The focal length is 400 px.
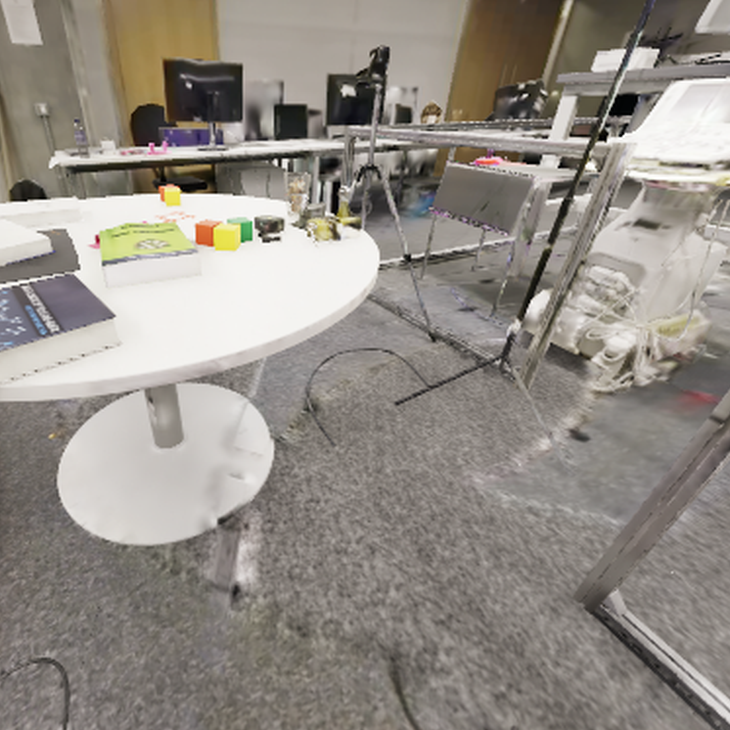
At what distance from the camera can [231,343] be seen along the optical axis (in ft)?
1.70

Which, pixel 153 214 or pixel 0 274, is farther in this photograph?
pixel 153 214

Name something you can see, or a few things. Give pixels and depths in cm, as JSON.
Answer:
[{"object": "green book", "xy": [147, 255], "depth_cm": 63.8}, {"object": "white book", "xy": [51, 214], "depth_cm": 87.1}, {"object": "small olive green vice", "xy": [347, 226], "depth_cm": 95.7}, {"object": "dark blue book", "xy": [32, 329], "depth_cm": 39.1}]

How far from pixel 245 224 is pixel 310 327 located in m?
0.44

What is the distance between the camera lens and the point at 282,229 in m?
0.97

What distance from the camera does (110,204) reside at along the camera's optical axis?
111.3 cm

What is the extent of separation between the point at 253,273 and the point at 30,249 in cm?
49.5

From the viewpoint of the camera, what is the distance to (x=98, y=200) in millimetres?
1148

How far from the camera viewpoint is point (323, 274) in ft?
2.52

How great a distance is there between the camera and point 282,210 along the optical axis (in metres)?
1.19

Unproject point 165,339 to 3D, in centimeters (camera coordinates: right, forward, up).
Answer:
(-29.4, 50.2, 3.8)

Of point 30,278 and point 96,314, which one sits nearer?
point 96,314

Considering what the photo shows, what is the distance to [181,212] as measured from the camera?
1.09 metres

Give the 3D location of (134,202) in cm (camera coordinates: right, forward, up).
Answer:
(-81.3, 115.6, 56.7)

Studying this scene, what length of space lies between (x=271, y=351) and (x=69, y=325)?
269 millimetres

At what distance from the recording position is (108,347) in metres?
0.46

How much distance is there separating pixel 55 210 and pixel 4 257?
1.130 feet
